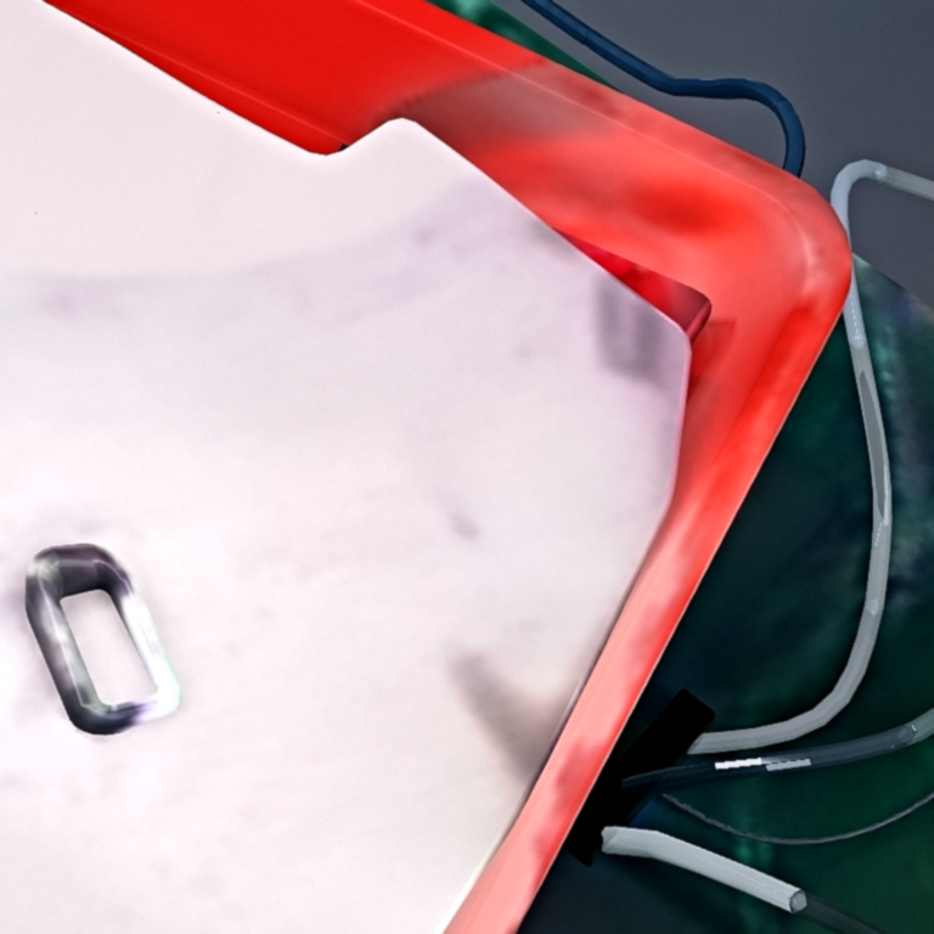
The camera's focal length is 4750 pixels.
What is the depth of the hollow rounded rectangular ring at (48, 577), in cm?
96.4
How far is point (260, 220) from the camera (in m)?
0.999
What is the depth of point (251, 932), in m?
0.938
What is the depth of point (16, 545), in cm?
96.7
